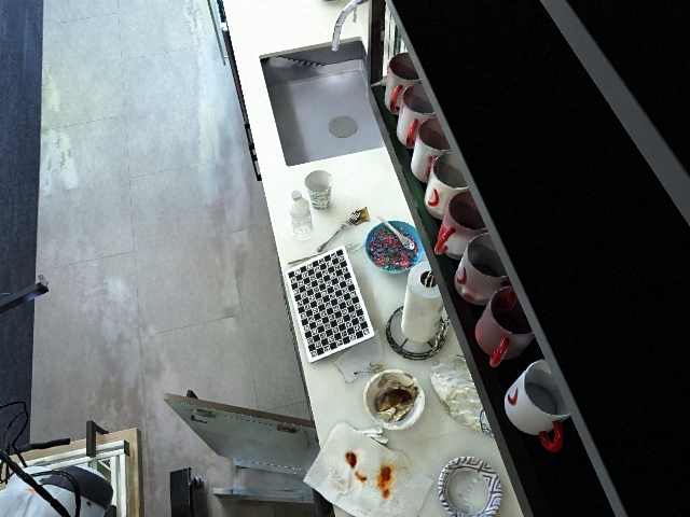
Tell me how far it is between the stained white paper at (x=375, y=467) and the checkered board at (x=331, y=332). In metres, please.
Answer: 0.37 m.
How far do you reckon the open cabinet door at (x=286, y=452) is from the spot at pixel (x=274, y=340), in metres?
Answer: 0.72 m.
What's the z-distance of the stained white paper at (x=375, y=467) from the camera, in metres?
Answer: 1.44 m.
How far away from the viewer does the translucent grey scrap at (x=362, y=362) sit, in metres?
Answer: 1.58 m.
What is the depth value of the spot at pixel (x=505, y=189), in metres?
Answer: 0.71 m.
